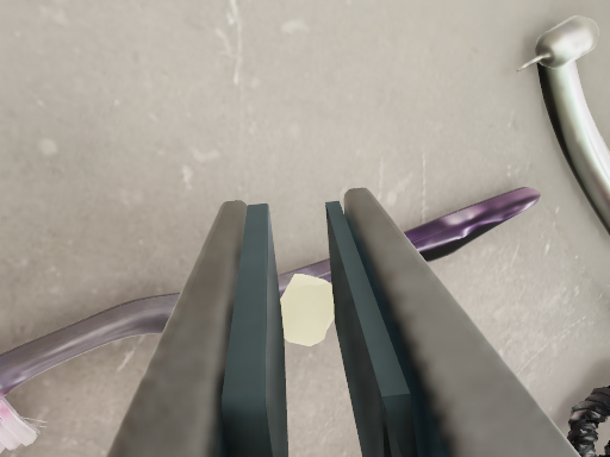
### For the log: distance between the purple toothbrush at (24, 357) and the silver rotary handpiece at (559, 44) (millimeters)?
161 millimeters

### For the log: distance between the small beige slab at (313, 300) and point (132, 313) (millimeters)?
59 millimeters

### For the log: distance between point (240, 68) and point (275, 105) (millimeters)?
13 millimeters

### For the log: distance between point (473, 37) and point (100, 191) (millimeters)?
113 millimeters

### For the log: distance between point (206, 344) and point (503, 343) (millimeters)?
171 millimeters

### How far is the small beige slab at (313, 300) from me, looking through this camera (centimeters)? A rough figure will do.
8 centimeters

